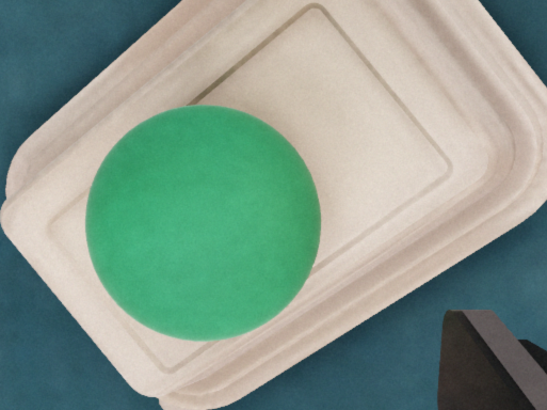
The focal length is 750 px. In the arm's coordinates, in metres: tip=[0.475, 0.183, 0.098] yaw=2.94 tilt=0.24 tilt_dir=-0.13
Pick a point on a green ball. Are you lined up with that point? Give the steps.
Green ball: at (172, 229)
Spot straight below the gripper: (239, 263)
Gap right in the picture ~ -0.015 m
Gap up in the picture ~ 0.009 m
Picture right, in the arm's axes = (cos(yaw), sin(yaw)) = (cos(2.94), sin(2.94)) = (-0.980, 0.200)
Picture up, in the arm's axes = (-sin(yaw), cos(yaw)) = (-0.200, -0.980)
Move = gap right * picture right + gap up * picture up = -0.015 * (-0.980, 0.200) + 0.009 * (-0.200, -0.980) = (0.013, -0.012) m
New position = tip + move = (0.475, 0.183) + (0.013, -0.012) = (0.488, 0.171) m
Length of the move = sqrt(0.013**2 + (-0.012)**2) = 0.018 m
Lined up (within 0.02 m)? 0.018 < 0.02, so yes
